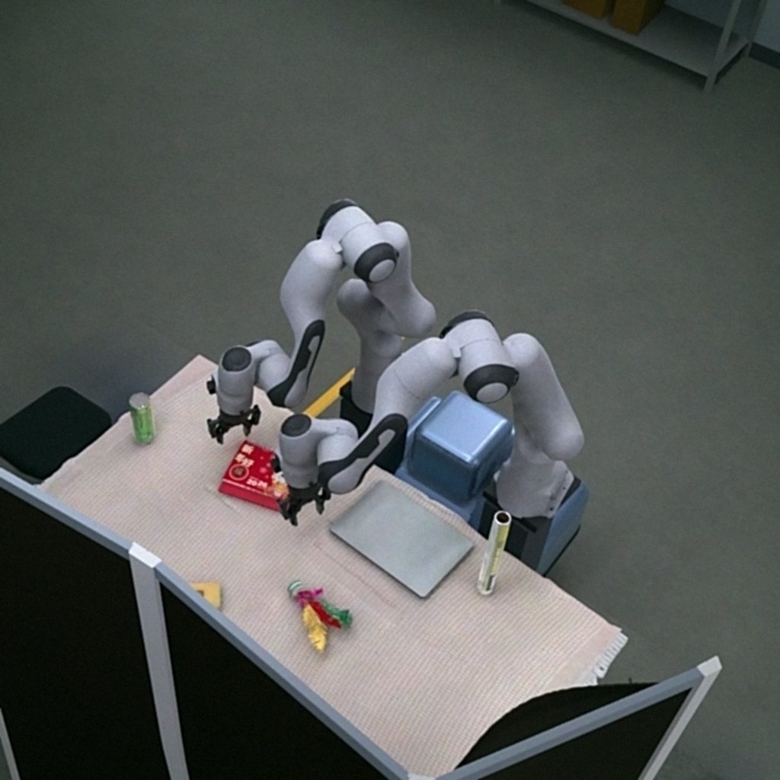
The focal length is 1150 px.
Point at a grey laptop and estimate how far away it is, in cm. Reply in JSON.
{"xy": [407, 544], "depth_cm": 285.3}
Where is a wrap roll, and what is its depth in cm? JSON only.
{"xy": [489, 570], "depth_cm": 270.6}
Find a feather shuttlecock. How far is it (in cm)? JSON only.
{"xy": [298, 591], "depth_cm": 271.6}
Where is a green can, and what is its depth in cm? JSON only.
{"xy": [145, 418], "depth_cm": 293.4}
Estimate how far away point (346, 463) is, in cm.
250.5
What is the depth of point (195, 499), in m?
2.91
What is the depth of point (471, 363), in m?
2.42
